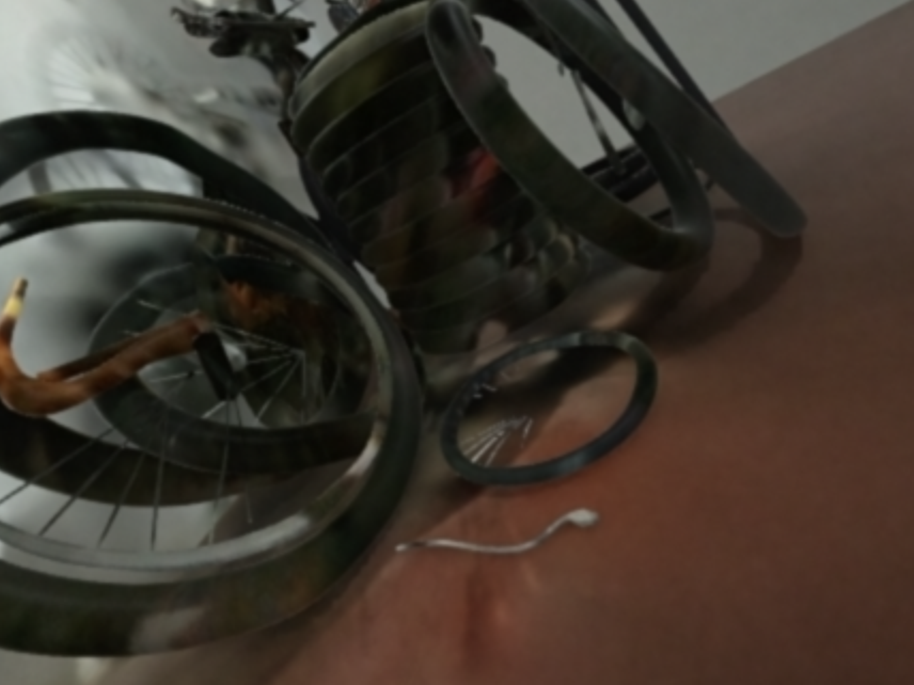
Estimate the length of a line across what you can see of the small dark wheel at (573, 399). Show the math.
Actual size ≈ 28.3 cm
Opposite edges: (440, 445), (657, 372)
Size in the image = √((657 − 440)² + (445 − 372)²) = 229 px
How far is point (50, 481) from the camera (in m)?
0.543
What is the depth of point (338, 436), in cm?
66.6
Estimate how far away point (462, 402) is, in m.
0.718
